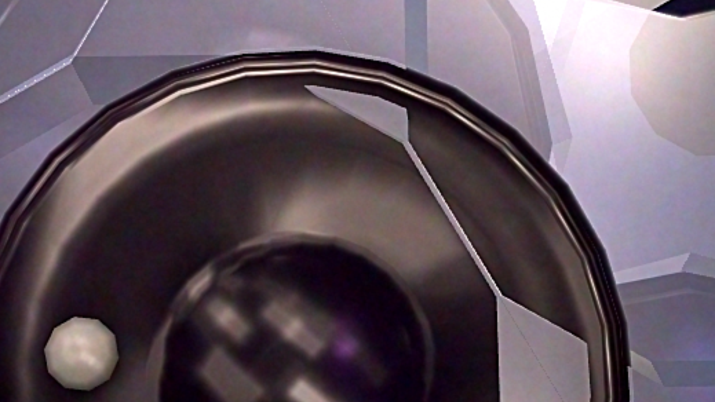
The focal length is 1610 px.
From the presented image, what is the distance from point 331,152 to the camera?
0.110 meters

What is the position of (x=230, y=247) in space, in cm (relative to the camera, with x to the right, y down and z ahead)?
(-0.9, 0.3, 10.9)

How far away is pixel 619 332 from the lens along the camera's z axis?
0.354 feet

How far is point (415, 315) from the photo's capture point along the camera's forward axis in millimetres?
108

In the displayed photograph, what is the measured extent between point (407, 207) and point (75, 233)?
0.074 ft

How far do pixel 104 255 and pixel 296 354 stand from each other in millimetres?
15

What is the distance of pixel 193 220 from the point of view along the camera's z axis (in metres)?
0.110

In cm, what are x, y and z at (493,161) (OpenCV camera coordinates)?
(0.9, -0.3, 11.0)

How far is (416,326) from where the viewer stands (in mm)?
108

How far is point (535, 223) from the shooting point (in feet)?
0.360

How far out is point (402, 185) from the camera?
0.110 metres

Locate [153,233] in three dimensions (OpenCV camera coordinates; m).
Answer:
(-0.014, 0.002, 0.110)

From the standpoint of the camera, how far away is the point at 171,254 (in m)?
0.109

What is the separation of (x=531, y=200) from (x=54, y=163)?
32 mm

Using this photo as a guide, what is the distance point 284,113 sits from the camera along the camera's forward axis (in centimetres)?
11.1

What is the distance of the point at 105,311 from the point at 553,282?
0.030m
